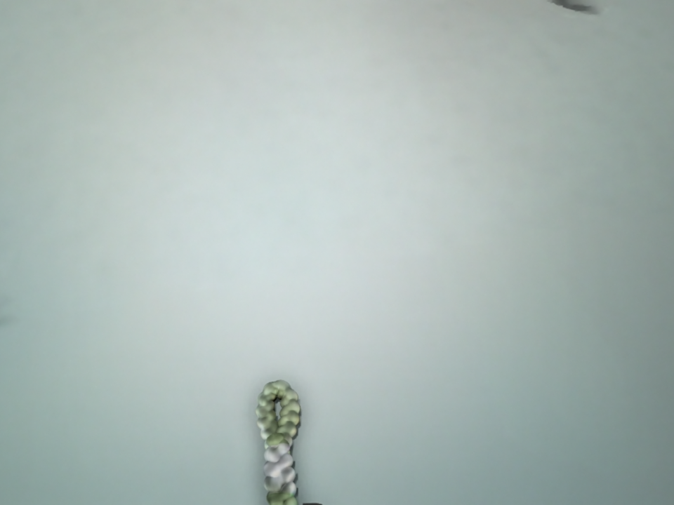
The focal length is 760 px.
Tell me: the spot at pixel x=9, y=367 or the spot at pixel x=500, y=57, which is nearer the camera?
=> spot at pixel x=9, y=367
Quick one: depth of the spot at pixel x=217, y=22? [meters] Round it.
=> 0.19
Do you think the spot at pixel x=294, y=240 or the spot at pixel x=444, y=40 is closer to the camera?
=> spot at pixel x=294, y=240
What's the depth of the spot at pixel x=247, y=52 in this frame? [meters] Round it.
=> 0.18
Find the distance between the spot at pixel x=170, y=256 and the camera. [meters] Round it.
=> 0.16
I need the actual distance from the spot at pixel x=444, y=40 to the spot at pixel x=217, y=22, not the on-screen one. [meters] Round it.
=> 0.06
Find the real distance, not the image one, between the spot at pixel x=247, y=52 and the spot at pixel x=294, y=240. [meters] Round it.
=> 0.05
